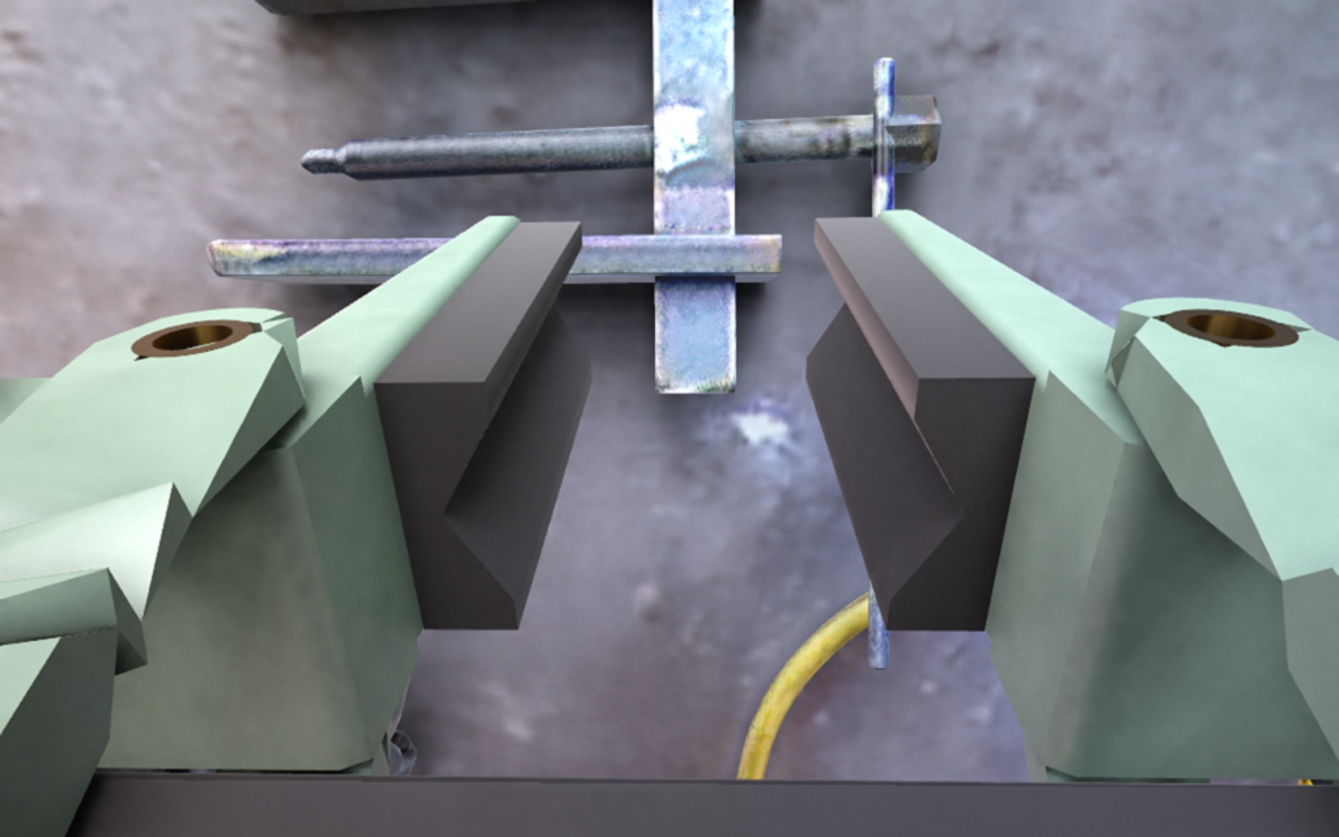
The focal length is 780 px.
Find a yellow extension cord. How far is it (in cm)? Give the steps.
Position in the image: (829, 634)
Edge pixels: (737, 774), (858, 597)
Span in pixels = √((858 - 737)² + (774 - 597)²) = 214 px
Actual span ≈ 4.8 cm
Distance = focal length × actual span / span in pixels = 780 × 4.8 / 214 = 17.5 cm
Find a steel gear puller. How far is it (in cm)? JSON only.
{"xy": [685, 249], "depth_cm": 14.3}
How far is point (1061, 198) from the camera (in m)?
0.165
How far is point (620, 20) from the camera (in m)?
0.164
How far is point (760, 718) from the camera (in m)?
0.173
